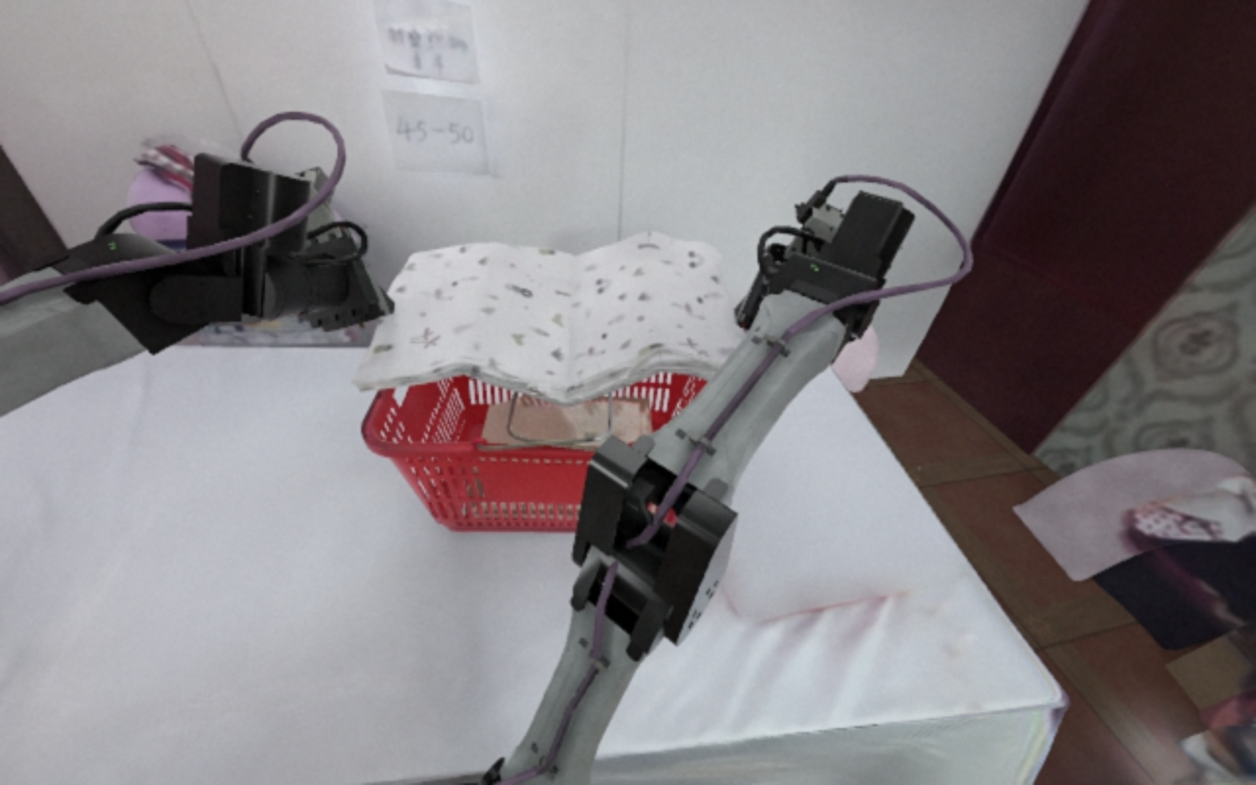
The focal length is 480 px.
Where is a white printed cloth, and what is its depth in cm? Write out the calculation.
Location: (634, 291)
Edge pixels: (375, 333), (733, 310)
Apparent size = √((733 - 375)² + (333 - 310)²) = 359 px
Real size ≈ 44.1 cm
Depth = focal length · real size / apparent size = 480 · 44.1 / 359 = 59.0 cm
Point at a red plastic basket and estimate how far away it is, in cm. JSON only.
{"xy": [521, 489], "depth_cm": 65.6}
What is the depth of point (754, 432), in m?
0.302
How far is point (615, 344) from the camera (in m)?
0.586
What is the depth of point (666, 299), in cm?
61.2
